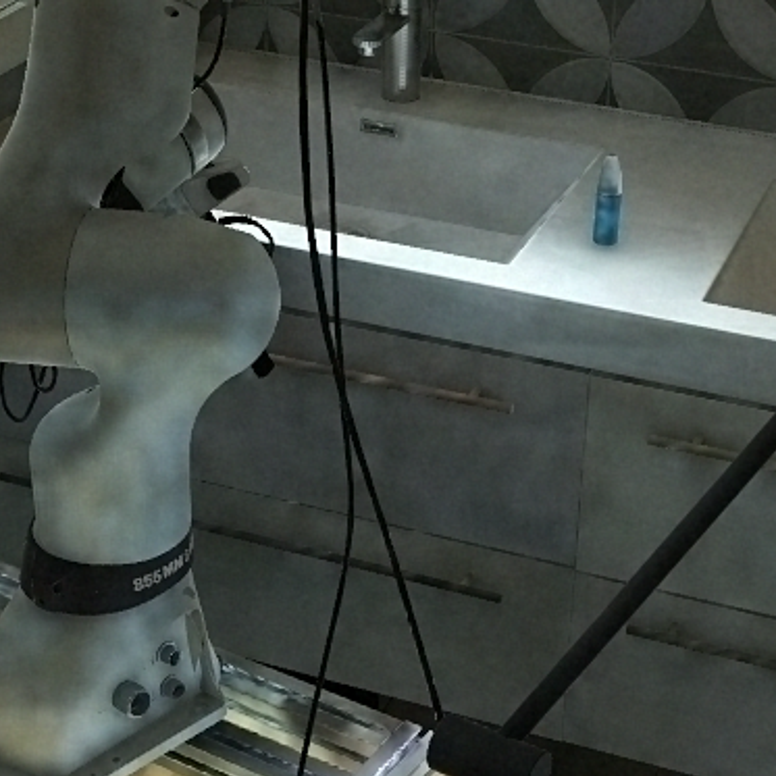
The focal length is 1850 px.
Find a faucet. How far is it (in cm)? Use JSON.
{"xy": [396, 42], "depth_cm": 217.1}
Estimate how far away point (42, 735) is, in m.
1.303
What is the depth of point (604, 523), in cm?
188.8
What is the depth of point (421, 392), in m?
1.850
